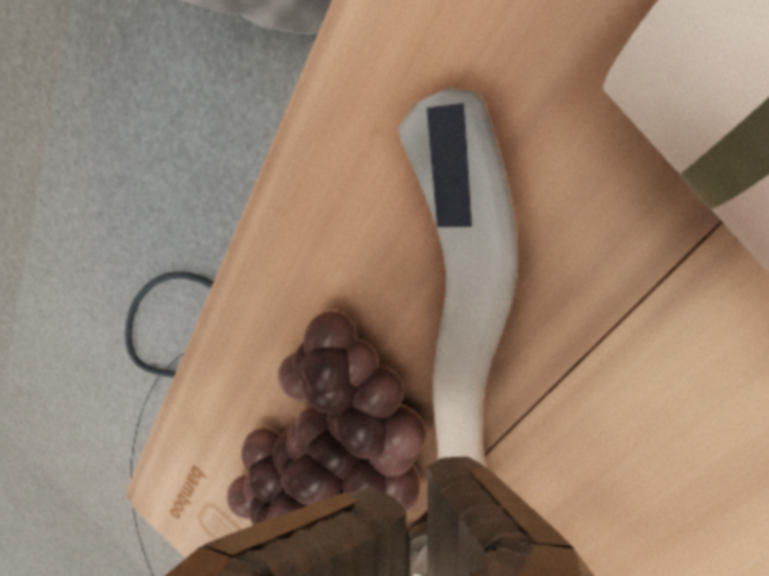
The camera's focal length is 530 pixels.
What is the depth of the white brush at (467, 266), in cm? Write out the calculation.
Physical span ≈ 11.1 cm
Opposite edges: (446, 88), (483, 397)
Span in pixels = sqrt((483 - 446)^2 + (397 - 88)^2) = 311 px
Depth = focal length * physical span / span in pixels = 530 * 11.1 / 311 = 18.9 cm
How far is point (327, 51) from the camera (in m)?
0.196
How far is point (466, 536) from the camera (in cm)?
10.7
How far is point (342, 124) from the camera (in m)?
0.203
